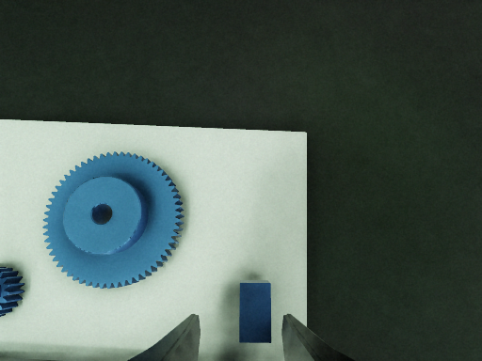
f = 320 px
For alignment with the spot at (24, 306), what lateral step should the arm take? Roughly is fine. left 10 cm
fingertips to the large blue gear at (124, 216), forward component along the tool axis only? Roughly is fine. approximately 3 cm
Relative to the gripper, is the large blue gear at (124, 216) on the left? yes
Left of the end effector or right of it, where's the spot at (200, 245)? left
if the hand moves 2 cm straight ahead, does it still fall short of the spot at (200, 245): yes
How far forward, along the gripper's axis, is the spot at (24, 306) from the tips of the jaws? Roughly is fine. approximately 2 cm
